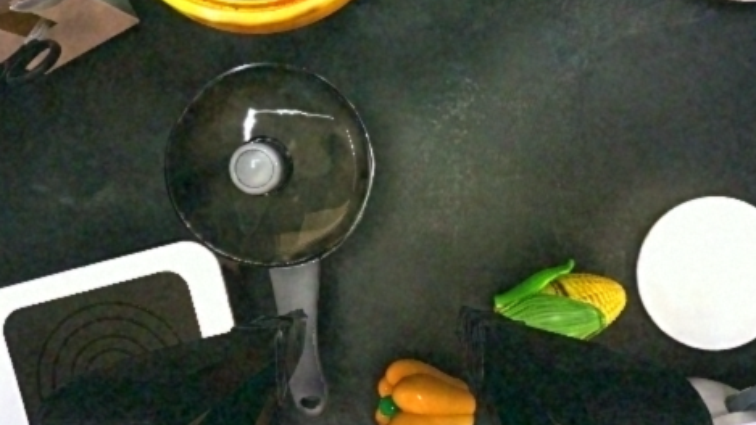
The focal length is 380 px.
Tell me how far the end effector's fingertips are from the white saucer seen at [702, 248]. The distance from the fingertips to the white saucer is 24.5 cm.
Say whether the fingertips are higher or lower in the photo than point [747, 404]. The fingertips are higher in the photo.
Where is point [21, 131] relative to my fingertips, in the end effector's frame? The hand-frame displacement from the fingertips to point [21, 131] is 24.5 cm left, 5.7 cm up and 13.0 cm forward.
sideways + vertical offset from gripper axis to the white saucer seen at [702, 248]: The in-plane displacement from the gripper axis to the white saucer seen at [702, 248] amounts to 21.3 cm right and 2.1 cm down.
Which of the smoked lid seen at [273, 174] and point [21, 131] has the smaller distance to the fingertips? Given the smoked lid seen at [273, 174] and point [21, 131], the closer one to the gripper is the smoked lid seen at [273, 174].
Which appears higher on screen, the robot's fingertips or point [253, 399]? In the photo, the robot's fingertips appear higher than point [253, 399].
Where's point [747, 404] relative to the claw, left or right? In the photo, point [747, 404] is found to the right of the gripper.
